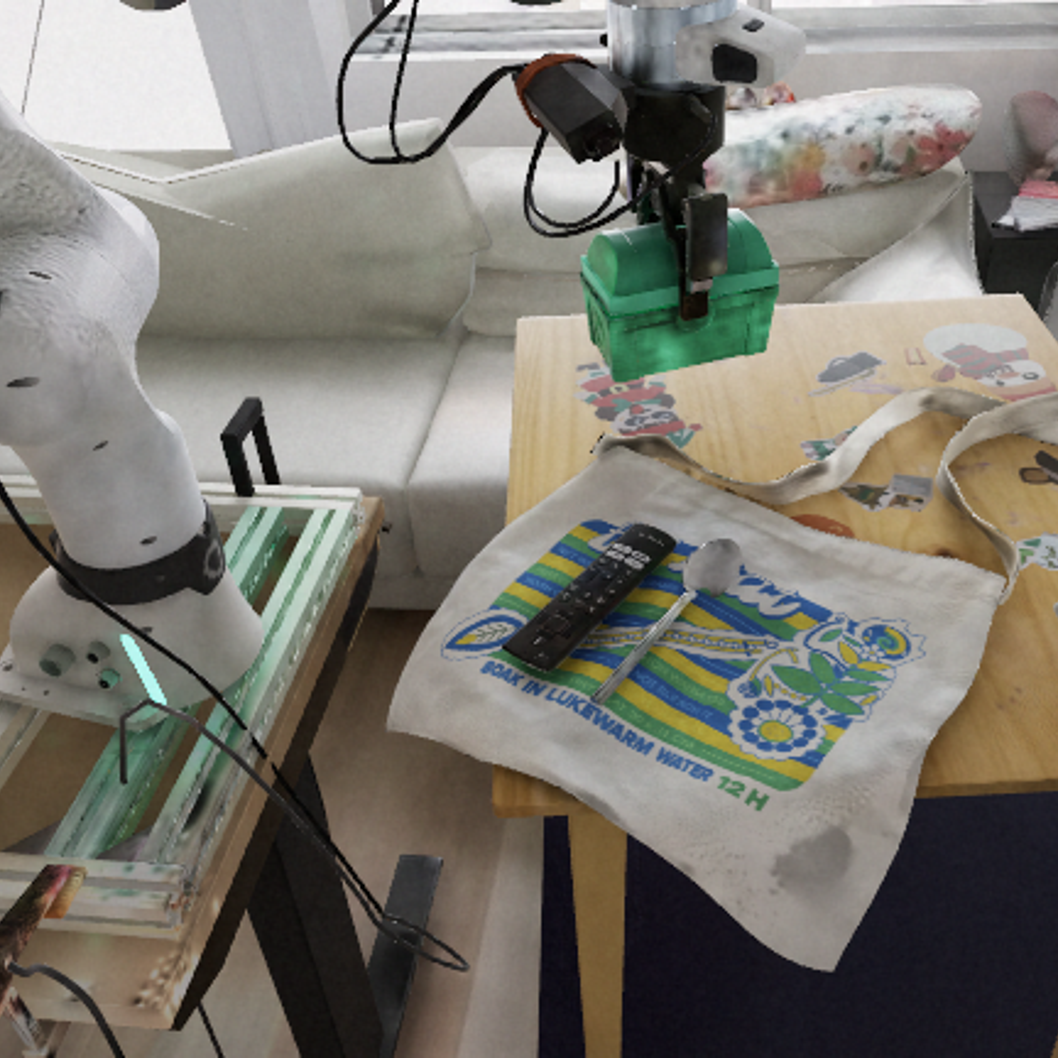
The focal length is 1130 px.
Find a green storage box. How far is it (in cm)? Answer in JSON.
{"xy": [630, 334], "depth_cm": 85.1}
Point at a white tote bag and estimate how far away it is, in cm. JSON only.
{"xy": [748, 689], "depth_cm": 70.1}
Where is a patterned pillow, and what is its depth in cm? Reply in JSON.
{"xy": [843, 143], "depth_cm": 215.5}
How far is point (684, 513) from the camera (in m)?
0.836
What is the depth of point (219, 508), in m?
1.183
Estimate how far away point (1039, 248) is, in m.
2.202
